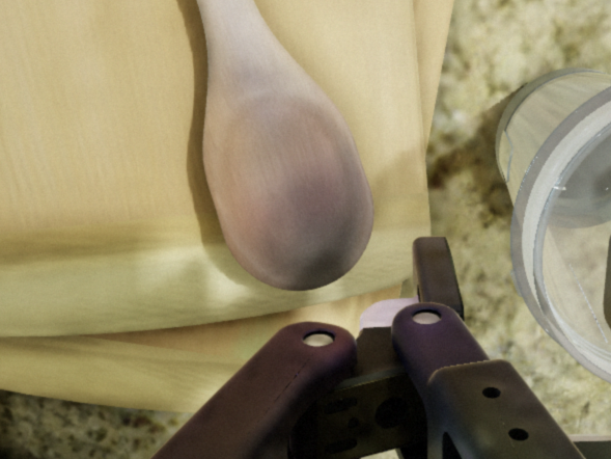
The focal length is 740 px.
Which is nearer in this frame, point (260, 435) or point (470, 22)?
point (260, 435)

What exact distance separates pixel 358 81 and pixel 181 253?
117 mm

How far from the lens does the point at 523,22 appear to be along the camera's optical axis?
342 mm

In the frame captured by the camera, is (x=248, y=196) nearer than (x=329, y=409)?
No

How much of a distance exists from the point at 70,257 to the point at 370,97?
0.16m

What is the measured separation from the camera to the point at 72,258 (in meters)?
0.37

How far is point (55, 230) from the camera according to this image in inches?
14.29

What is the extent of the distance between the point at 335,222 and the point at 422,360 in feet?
0.70

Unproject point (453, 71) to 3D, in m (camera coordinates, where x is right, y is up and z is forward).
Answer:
(0.072, 0.077, 0.353)

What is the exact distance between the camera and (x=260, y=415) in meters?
0.10

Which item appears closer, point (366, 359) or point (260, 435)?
point (260, 435)

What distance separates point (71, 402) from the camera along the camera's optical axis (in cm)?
43.2

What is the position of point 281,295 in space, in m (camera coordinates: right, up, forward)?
(-0.011, -0.032, 0.363)

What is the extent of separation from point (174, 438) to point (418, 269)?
0.07 meters

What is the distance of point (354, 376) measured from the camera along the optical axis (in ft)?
0.39

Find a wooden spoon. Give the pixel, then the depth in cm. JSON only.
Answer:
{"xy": [257, 141], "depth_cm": 32.4}

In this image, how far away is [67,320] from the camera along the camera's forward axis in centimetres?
37.8

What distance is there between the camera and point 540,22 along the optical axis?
34.1cm
